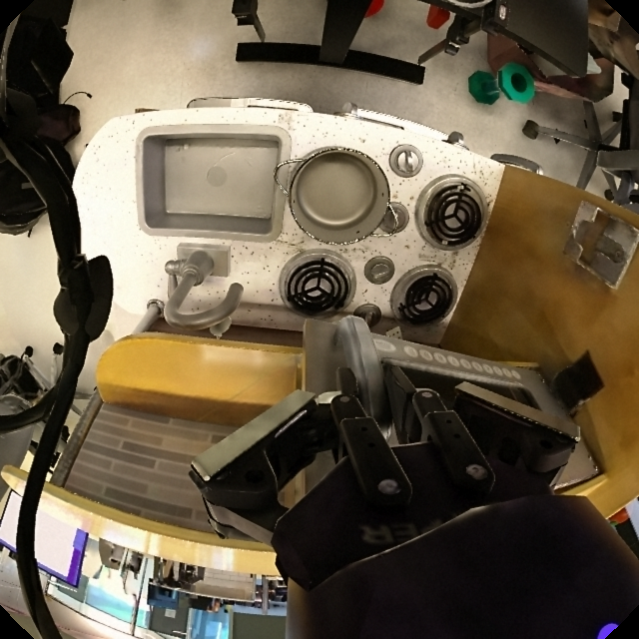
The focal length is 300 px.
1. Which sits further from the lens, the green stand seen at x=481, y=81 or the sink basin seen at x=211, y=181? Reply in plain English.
The green stand is the farther one.
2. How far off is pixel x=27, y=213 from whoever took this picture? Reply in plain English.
Close to 654mm.
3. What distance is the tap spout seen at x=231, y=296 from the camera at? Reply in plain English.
Roughly 343mm.
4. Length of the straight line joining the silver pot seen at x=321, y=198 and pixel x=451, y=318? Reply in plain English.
Looks like 351mm.
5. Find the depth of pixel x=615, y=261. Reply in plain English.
Maybe 195mm.
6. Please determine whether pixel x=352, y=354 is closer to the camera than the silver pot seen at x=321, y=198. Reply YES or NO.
YES
